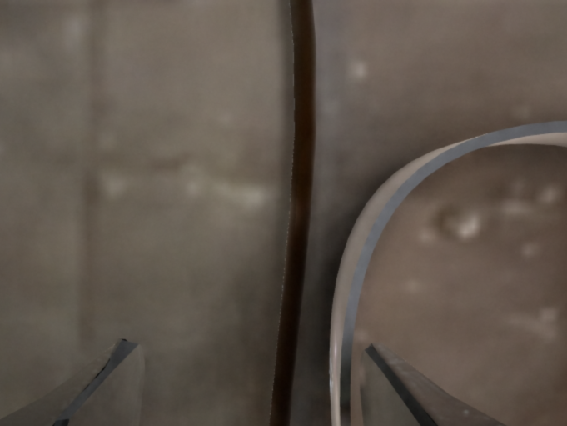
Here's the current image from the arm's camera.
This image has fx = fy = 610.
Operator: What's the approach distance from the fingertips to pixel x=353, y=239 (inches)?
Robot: 1.4in
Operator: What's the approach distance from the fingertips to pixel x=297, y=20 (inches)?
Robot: 2.9in
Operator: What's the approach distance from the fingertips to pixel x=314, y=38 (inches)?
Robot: 2.8in
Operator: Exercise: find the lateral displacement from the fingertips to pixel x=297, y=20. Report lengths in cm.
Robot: right by 1.3cm
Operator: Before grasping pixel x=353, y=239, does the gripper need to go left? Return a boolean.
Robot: false
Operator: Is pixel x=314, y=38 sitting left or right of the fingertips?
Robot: right
